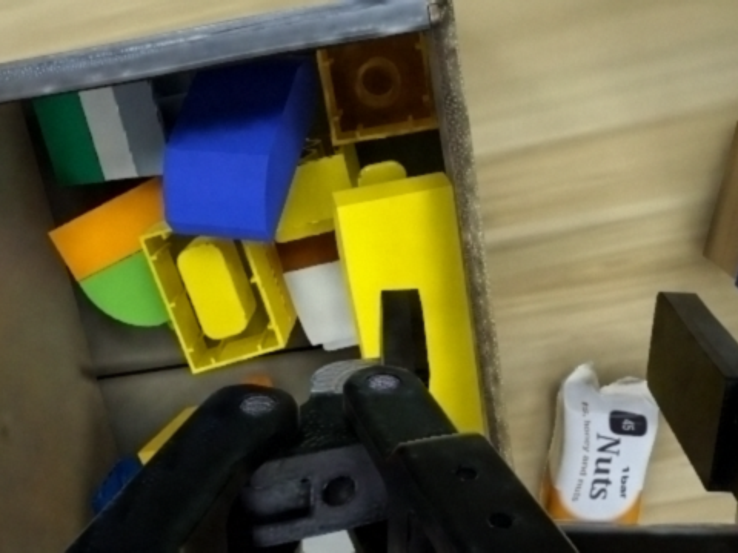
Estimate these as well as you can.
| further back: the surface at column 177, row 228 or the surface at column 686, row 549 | The surface at column 177, row 228 |
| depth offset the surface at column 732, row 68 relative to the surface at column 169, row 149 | 6.0 centimetres |
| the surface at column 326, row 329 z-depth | 29.6 centimetres |
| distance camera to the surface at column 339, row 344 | 30.5 centimetres |
